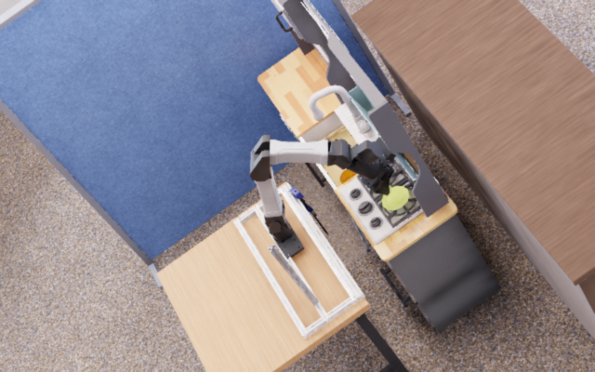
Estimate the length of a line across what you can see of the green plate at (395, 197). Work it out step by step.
Actual size ≈ 9.5 cm
Opposite edges: (385, 208), (406, 188)
Size in pixels = sqrt((406 - 385)^2 + (208 - 188)^2) = 29 px
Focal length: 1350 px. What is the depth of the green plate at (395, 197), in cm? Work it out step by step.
Distance = focal length * actual size / size in pixels = 1350 * 9.5 / 29 = 442.2 cm
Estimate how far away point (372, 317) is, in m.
4.871
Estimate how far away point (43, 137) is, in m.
4.900
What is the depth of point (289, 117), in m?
4.878
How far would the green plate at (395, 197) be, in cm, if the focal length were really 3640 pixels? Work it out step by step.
Distance = focal length * actual size / size in pixels = 3640 * 9.5 / 29 = 1192.4 cm
